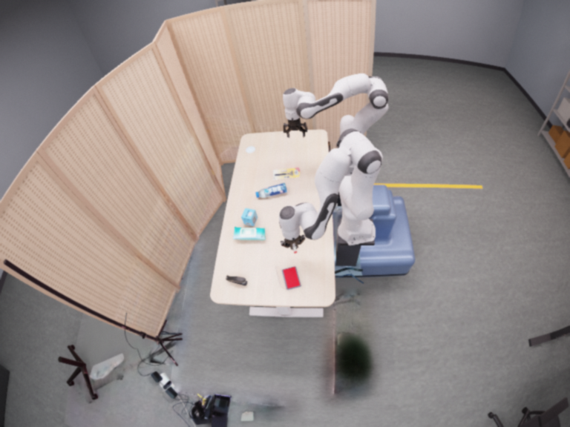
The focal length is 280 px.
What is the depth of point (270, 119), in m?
2.586
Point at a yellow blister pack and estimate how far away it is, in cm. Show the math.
Location: (277, 173)
Endpoints: (273, 175), (299, 172)
Apparent span = √((299 - 273)² + (175 - 172)²) = 26 px
True span ≈ 18.6 cm
Depth = focal length × true span / apparent span = 280 × 18.6 / 26 = 200.3 cm
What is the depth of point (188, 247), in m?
2.452
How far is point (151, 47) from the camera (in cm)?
141.0
